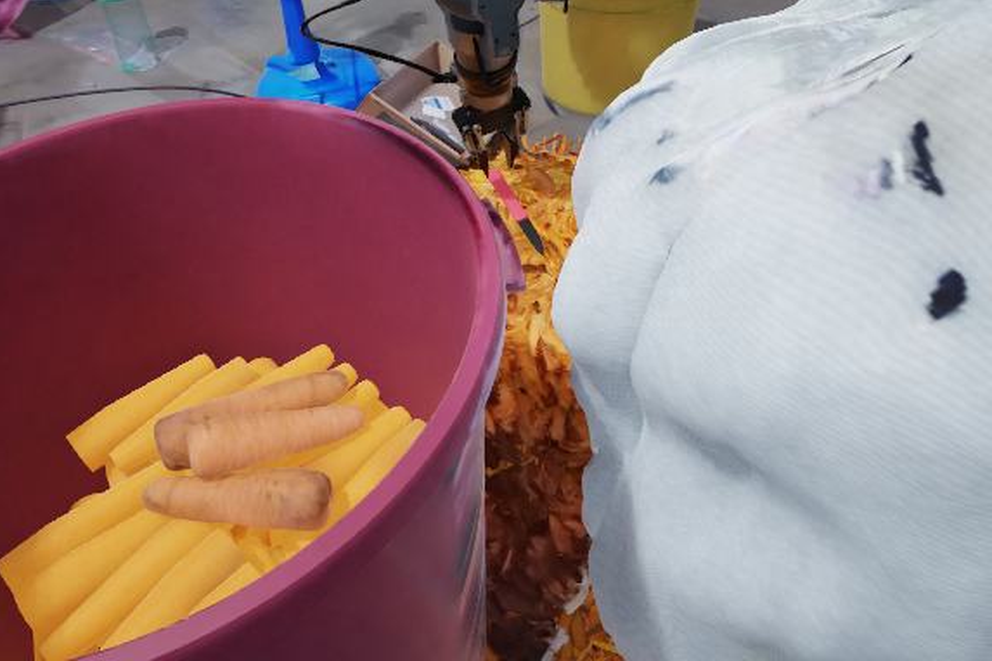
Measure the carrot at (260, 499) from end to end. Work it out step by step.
Real size ≈ 15.1 cm
Opposite edges: (142, 499), (333, 499)
Apparent size = 333 - 142 = 191 px
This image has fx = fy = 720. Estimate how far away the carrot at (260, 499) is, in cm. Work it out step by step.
Depth = focal length × real size / apparent size = 720 × 15.1 / 191 = 56.9 cm
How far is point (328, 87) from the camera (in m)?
1.594
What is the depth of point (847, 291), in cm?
31.0
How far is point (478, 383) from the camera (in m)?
0.348
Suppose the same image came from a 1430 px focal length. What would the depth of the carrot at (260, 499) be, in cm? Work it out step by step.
Depth = focal length × real size / apparent size = 1430 × 15.1 / 191 = 113.1 cm
